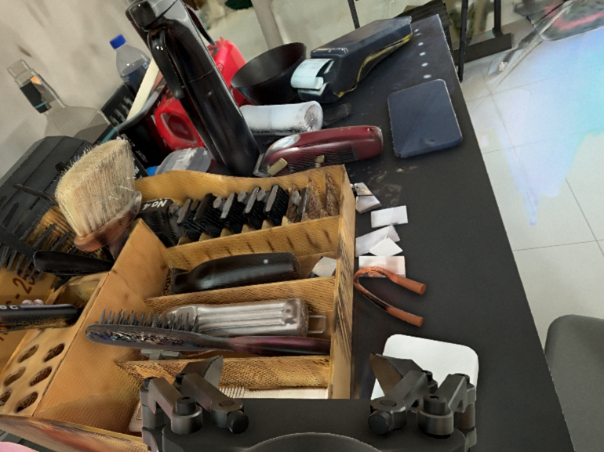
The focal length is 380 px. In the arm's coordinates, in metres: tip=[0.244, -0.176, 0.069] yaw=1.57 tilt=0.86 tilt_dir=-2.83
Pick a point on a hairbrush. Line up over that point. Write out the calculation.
Hairbrush: at (275, 346)
Going straight down, the gripper lands at: (339, 419)
Error right in the image ~ -0.041 m
Error up in the image ~ 0.057 m
Image right, in the arm's axes = (cos(yaw), sin(yaw)) = (cos(1.57), sin(1.57)) = (0.001, 1.000)
Image up, in the arm's axes = (-sin(yaw), cos(yaw)) = (-1.000, 0.001)
Move = error right * image right + error up * image up = -0.041 * (0.001, 1.000) + 0.057 * (-1.000, 0.001) = (-0.057, -0.041) m
New position = tip + move = (0.244, -0.176) + (-0.057, -0.041) = (0.187, -0.217) m
Distance to move = sqrt((-0.057)**2 + (-0.041)**2) = 0.070 m
Lined up already (within 0.02 m)? 0.070 >= 0.02, so no
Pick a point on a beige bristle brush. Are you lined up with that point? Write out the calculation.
Beige bristle brush: at (103, 177)
Going straight down, the gripper lands at: (339, 419)
Error right in the image ~ -0.165 m
Error up in the image ~ 0.195 m
Image right, in the arm's axes = (cos(yaw), sin(yaw)) = (cos(1.57), sin(1.57)) = (0.001, 1.000)
Image up, in the arm's axes = (-sin(yaw), cos(yaw)) = (-1.000, 0.001)
Move = error right * image right + error up * image up = -0.165 * (0.001, 1.000) + 0.195 * (-1.000, 0.001) = (-0.195, -0.165) m
New position = tip + move = (0.244, -0.176) + (-0.195, -0.165) = (0.049, -0.341) m
Distance to move = sqrt((-0.195)**2 + (-0.165)**2) = 0.255 m
Lined up (within 0.02 m)? 0.255 >= 0.02, so no
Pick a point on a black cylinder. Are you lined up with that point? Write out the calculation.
Black cylinder: at (231, 150)
Going straight down, the gripper lands at: (339, 419)
Error right in the image ~ -0.097 m
Error up in the image ~ 0.387 m
Image right, in the arm's axes = (cos(yaw), sin(yaw)) = (cos(1.57), sin(1.57)) = (0.001, 1.000)
Image up, in the arm's axes = (-sin(yaw), cos(yaw)) = (-1.000, 0.001)
Move = error right * image right + error up * image up = -0.097 * (0.001, 1.000) + 0.387 * (-1.000, 0.001) = (-0.387, -0.097) m
New position = tip + move = (0.244, -0.176) + (-0.387, -0.097) = (-0.143, -0.273) m
Distance to move = sqrt((-0.387)**2 + (-0.097)**2) = 0.399 m
Lined up (within 0.02 m)? 0.399 >= 0.02, so no
